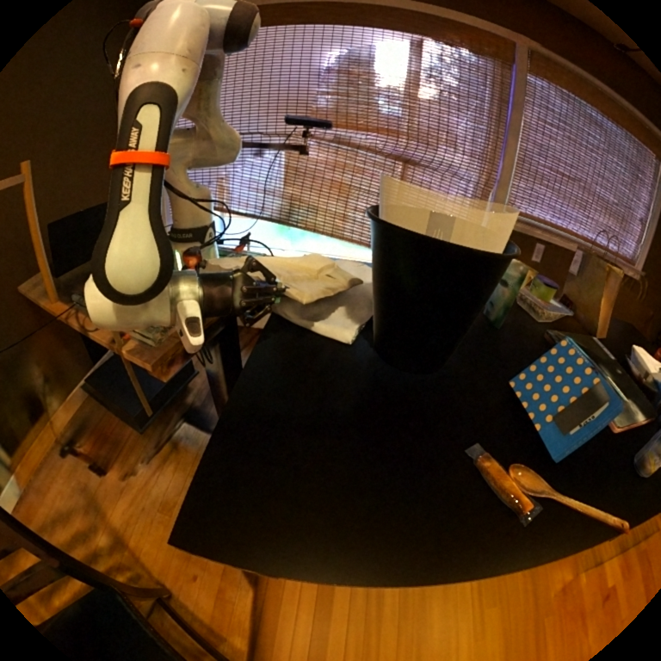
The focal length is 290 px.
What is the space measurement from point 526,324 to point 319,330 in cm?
65.8

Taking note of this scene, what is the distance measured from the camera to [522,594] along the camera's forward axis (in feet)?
1.973

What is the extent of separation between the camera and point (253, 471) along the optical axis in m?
0.346

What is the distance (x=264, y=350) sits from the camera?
556mm

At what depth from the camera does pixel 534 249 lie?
1.442 m

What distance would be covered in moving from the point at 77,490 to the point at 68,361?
26.15 inches

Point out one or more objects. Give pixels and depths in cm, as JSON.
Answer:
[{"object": "dark chair", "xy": [157, 596], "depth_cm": 47.8}, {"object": "blue polka-dot box", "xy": [574, 392], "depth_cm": 37.7}, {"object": "white cloth", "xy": [318, 280], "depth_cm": 61.9}, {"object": "brown snack packet", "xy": [493, 466], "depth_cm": 34.3}, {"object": "tub", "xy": [549, 288], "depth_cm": 75.4}, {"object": "wooden spoon", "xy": [520, 477], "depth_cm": 34.2}]

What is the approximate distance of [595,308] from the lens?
2.401 ft

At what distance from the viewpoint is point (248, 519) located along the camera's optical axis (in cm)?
28.8

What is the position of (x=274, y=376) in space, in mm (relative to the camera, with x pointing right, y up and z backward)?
(-100, -81, -500)

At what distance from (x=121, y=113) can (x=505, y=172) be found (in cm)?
169.3

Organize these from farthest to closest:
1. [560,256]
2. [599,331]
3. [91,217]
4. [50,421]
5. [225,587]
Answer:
[560,256] > [50,421] > [91,217] > [599,331] > [225,587]

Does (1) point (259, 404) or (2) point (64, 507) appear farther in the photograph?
(2) point (64, 507)

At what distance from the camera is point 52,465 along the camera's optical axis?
812mm

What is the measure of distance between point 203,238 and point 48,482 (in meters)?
1.362

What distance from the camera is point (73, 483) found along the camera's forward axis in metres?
0.793

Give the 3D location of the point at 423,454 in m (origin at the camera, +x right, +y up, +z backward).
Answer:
(0.140, -0.185, -0.390)

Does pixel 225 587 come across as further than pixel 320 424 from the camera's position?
Yes
